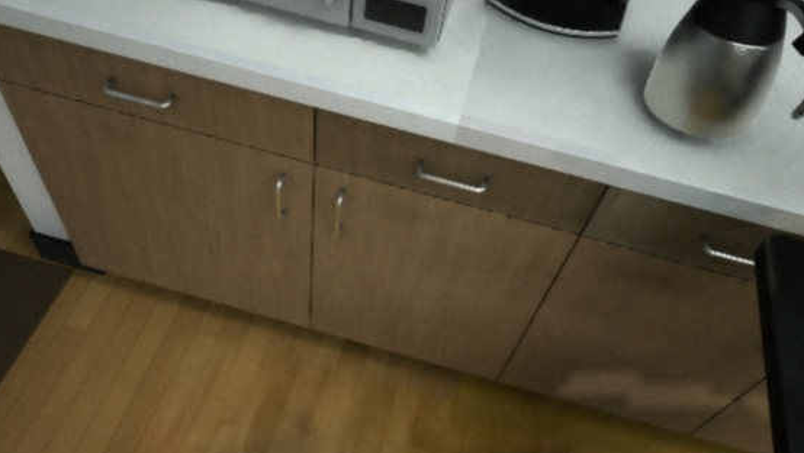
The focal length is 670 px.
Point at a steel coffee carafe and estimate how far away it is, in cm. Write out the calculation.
Location: (691, 86)
Edges: (676, 25), (774, 80)
Size in the image = sqrt((774 - 676)^2 + (80 - 25)^2) = 112 px
Physical size ≈ 13.9 cm
Depth = focal length * physical size / size in the image = 670 * 13.9 / 112 = 83.2 cm
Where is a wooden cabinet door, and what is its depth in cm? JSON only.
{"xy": [636, 340], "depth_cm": 122.9}
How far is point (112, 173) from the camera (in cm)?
122.3
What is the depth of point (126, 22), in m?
0.927
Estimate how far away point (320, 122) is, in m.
0.991
